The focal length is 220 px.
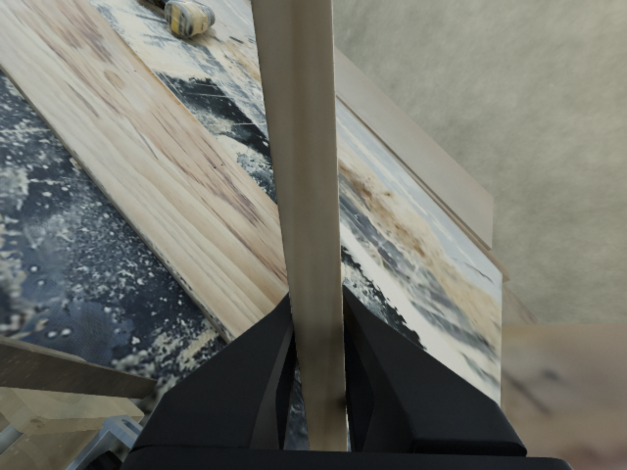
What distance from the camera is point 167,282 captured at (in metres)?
0.247

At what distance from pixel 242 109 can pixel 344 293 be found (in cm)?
55.8

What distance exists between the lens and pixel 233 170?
36.7 cm

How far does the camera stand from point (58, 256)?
0.699ft

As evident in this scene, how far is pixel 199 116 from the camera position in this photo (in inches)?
16.76

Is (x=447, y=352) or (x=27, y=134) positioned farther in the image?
(x=447, y=352)

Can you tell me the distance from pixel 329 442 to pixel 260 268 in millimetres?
218

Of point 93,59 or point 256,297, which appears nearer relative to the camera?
point 256,297

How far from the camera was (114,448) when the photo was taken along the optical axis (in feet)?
0.554

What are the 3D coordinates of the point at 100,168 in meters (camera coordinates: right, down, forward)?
(-0.256, -0.079, 0.261)

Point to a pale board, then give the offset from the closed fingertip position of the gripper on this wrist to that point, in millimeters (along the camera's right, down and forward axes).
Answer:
(310, 201), offset (-4, -40, -56)

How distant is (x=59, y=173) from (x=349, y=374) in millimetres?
373

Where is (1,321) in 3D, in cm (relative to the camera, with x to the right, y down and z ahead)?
(-25.2, 7.0, 17.5)

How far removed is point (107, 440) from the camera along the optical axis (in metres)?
0.127

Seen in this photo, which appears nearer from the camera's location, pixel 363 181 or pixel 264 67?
pixel 264 67

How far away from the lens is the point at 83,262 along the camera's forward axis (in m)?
0.220

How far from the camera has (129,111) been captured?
327 millimetres

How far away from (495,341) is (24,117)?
0.915m
